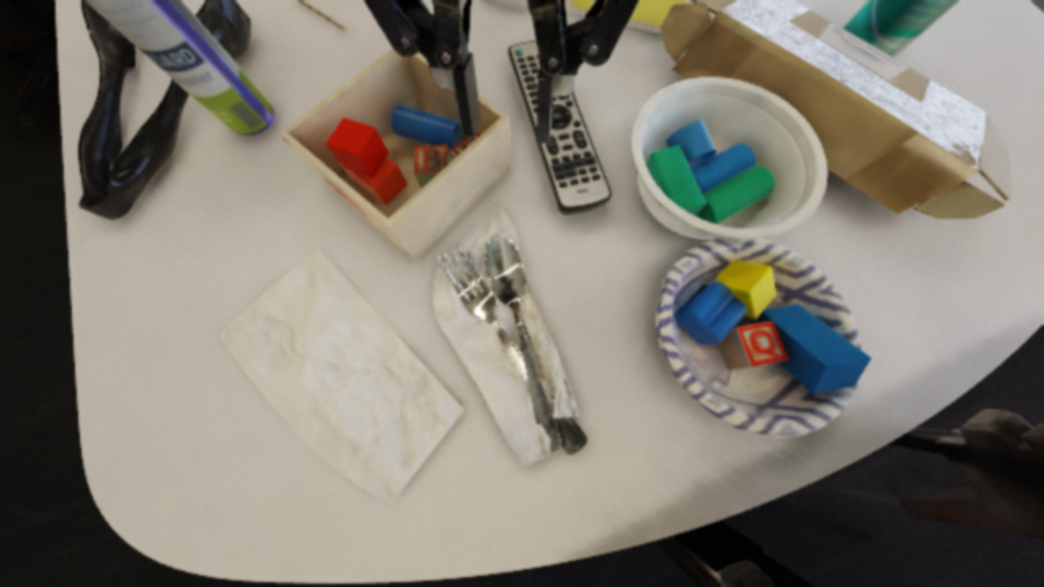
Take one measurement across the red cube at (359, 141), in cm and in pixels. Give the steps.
Physical size ≈ 4.1 cm
Edge pixels: (347, 167), (368, 125)
Size in the image = √((368 − 347)² + (167 − 125)²) = 47 px
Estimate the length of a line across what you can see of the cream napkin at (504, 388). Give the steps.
Physical size ≈ 17.5 cm
Edge pixels: (437, 270), (544, 458)
Size in the image = √((544 − 437)² + (458 − 270)²) = 216 px
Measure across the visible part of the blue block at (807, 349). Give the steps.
Physical size ≈ 4.3 cm
Edge pixels: (790, 373), (826, 324)
Size in the image = √((826 − 790)² + (373 − 324)²) = 61 px
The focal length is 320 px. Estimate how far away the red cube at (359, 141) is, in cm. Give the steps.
Distance from the camera = focal length × physical size ÷ size in the image = 320 × 4.1 ÷ 47 = 27.9 cm
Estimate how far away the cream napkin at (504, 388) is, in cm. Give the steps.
Distance from the camera = focal length × physical size ÷ size in the image = 320 × 17.5 ÷ 216 = 25.9 cm
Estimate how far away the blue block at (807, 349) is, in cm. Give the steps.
Distance from the camera = focal length × physical size ÷ size in the image = 320 × 4.3 ÷ 61 = 22.6 cm
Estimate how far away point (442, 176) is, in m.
0.243
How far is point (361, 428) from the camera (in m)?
0.246
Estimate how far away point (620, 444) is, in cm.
24.9
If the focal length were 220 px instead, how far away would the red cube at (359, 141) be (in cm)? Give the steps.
Distance from the camera = focal length × physical size ÷ size in the image = 220 × 4.1 ÷ 47 = 19.2 cm
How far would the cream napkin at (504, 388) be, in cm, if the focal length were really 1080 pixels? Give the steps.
Distance from the camera = focal length × physical size ÷ size in the image = 1080 × 17.5 ÷ 216 = 87.5 cm
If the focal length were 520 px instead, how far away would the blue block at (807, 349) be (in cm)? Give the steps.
Distance from the camera = focal length × physical size ÷ size in the image = 520 × 4.3 ÷ 61 = 36.7 cm
